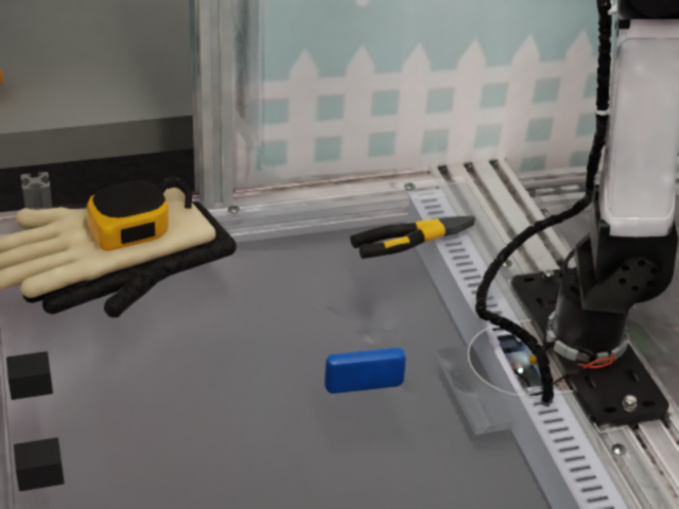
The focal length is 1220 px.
In this image, the depth of the blue rounded block seen at (340, 365) is roughly 1.01 m.
distance from the pliers seen at (437, 227) to the tape measure seen at (114, 216) is roughly 0.32 m
The z-distance from the camera to the pliers seen at (437, 227) is 1.21 m.
Comparing how far the cream glove seen at (66, 239) and the spot at (473, 115) are from the camera, the nearer is the cream glove seen at (66, 239).
The estimated depth of the tape measure seen at (114, 216) from the camera is 1.11 m.
The black glove seen at (128, 278) appears at a camera distance of 1.12 m.
The z-distance from the camera to the spot at (500, 99) is 1.30 m.
Seen from the camera, the spot at (349, 41) lies at a depth of 1.21 m.
